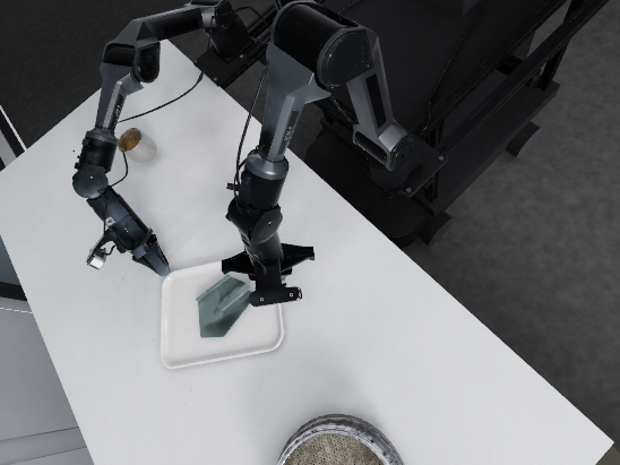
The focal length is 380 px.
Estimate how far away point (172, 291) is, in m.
0.82
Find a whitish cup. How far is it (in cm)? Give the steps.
Pixel: (139, 155)
Edge pixels: (124, 132), (152, 160)
Span in the image = √((152 - 124)² + (160 - 132)²) = 40 px
Actual span ≈ 9.5 cm
Depth = focal length · actual span / span in the image = 380 · 9.5 / 40 = 90.2 cm
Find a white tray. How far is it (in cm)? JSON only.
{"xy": [181, 296], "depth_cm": 81.1}
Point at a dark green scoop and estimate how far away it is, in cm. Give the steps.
Pixel: (232, 300)
Edge pixels: (200, 331), (239, 280)
Span in the image = √((239 - 200)² + (331 - 280)²) = 64 px
Actual span ≈ 12.3 cm
Depth = focal length · actual span / span in the image = 380 · 12.3 / 64 = 73.0 cm
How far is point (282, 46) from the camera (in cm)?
43.3
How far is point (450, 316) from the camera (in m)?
0.67
